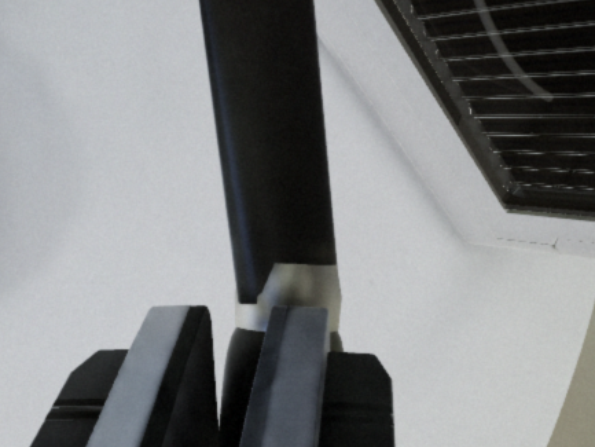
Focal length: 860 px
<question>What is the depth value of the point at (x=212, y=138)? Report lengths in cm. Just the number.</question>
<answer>37.8</answer>
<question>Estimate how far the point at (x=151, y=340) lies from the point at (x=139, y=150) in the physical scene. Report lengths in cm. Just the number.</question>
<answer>27.5</answer>
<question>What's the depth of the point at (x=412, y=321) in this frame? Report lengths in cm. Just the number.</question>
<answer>47.4</answer>
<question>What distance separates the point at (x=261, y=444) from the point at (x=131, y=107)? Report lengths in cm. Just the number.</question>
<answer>29.5</answer>
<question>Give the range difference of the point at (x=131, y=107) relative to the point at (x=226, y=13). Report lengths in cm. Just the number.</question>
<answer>25.2</answer>
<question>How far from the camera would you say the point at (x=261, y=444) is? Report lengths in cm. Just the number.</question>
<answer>7.0</answer>
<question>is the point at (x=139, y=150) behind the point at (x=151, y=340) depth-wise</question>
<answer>yep</answer>
